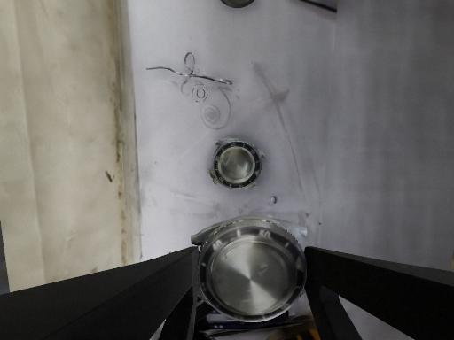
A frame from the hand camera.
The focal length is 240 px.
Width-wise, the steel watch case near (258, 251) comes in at 1.5 inches.
